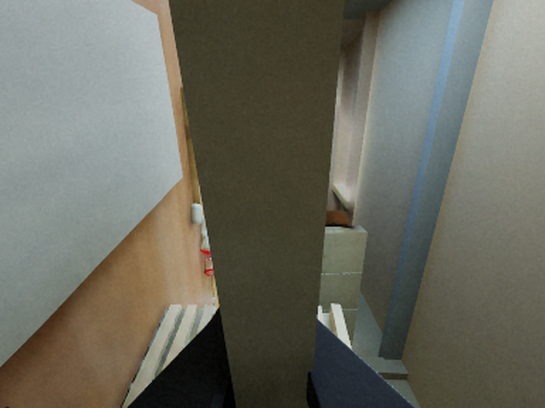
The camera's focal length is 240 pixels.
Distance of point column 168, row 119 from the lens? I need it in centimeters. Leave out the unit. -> 40.2
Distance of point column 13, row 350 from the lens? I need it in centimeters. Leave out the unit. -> 16.0
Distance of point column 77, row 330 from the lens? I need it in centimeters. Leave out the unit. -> 23.8
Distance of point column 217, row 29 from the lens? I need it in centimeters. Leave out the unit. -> 2.3
